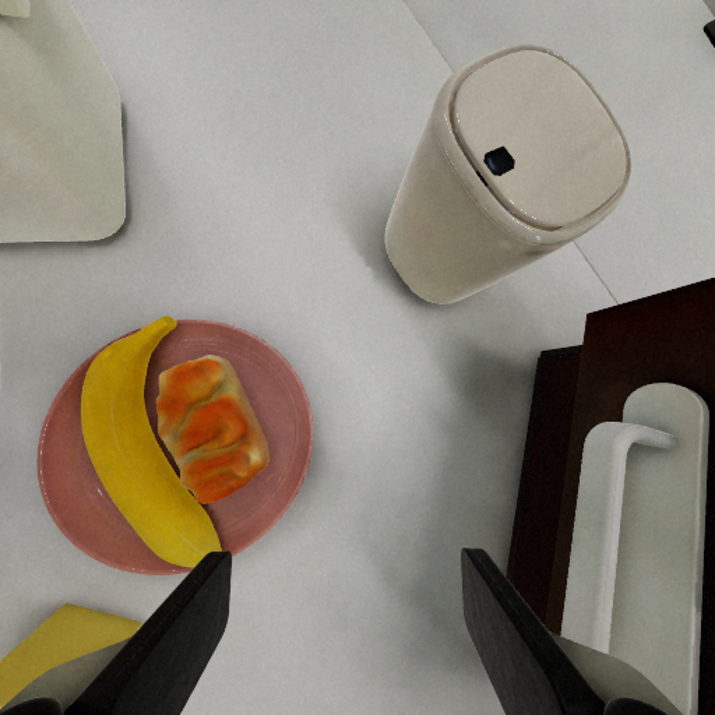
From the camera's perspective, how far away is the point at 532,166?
0.487ft

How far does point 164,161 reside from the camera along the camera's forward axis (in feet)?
0.811

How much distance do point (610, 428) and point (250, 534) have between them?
0.252m

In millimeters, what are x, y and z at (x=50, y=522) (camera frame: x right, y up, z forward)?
(-248, -134, 199)

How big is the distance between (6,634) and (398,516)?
1.045 feet

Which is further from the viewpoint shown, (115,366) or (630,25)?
(630,25)

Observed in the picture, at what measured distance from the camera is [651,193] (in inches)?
14.64

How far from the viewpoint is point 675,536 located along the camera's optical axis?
106mm

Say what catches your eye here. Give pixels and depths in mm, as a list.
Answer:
- beige lidded bin [529, 179]: 147 mm
- yellow banana [115, 450]: 179 mm

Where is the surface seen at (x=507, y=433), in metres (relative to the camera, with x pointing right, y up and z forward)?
(0.172, -0.087, 0.281)

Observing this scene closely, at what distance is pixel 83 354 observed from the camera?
0.709 feet

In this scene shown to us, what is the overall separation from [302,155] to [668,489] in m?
0.387

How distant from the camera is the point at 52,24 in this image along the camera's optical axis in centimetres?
16.3

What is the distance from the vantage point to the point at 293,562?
0.745 ft

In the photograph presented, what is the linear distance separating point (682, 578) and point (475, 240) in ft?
0.620

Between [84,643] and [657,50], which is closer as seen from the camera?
[84,643]

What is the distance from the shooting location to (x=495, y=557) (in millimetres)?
262
